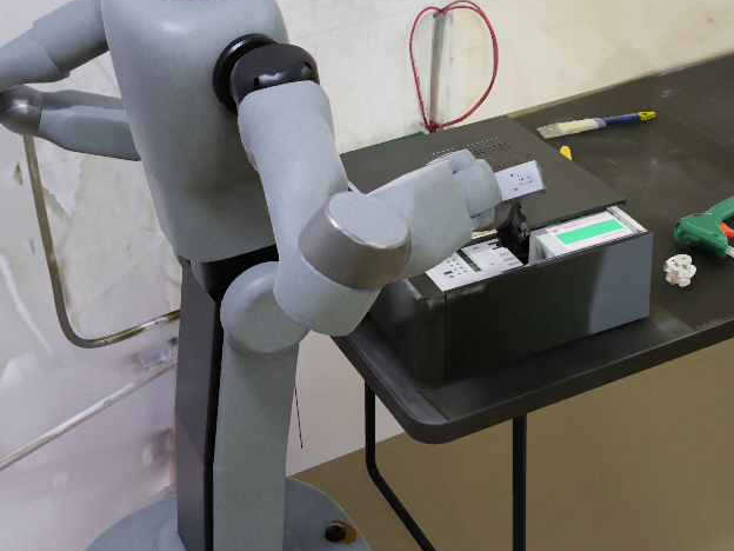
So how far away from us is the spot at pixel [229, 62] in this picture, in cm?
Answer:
About 136cm.
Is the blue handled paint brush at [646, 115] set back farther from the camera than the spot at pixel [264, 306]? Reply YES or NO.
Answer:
YES.
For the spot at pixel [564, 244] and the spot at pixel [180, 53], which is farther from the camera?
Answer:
The spot at pixel [564, 244].
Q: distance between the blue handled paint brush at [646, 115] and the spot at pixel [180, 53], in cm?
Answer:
About 122cm.
